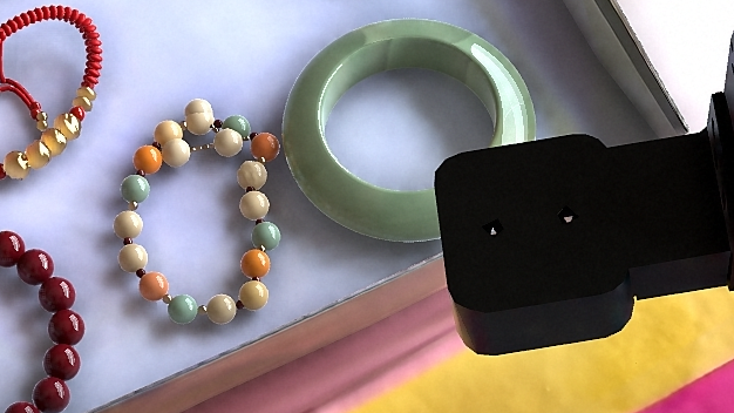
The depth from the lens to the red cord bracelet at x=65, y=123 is 1.22 m.
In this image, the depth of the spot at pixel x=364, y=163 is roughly 1.22 m.
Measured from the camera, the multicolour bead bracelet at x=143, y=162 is 1.21 m away.
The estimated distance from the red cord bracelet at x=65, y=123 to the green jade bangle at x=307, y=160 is 0.08 m.
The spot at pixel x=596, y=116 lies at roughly 1.23 m from the camera.
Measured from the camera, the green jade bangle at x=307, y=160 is 1.20 m away.
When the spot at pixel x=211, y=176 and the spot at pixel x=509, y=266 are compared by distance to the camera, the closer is the spot at pixel x=509, y=266.
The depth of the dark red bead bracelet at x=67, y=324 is 1.18 m.
